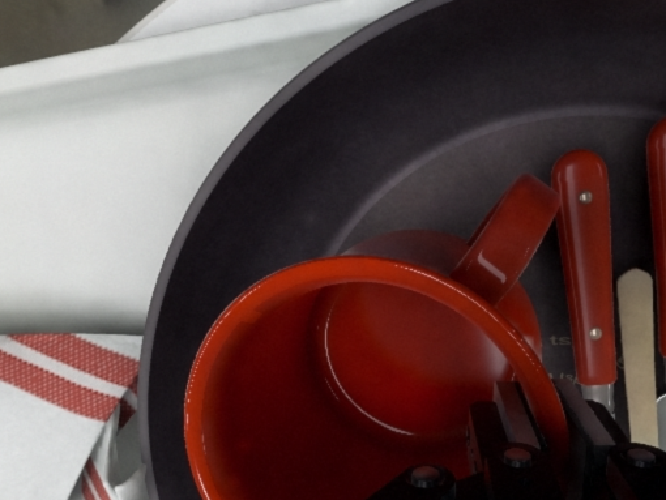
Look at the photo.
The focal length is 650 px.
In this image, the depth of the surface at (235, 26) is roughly 0.235 m.
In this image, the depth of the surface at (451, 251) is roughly 0.184 m.
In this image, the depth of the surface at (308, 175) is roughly 0.240 m.
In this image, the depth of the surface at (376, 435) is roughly 0.228 m.
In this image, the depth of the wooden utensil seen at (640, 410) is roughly 0.233 m.
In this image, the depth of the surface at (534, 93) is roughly 0.226 m.
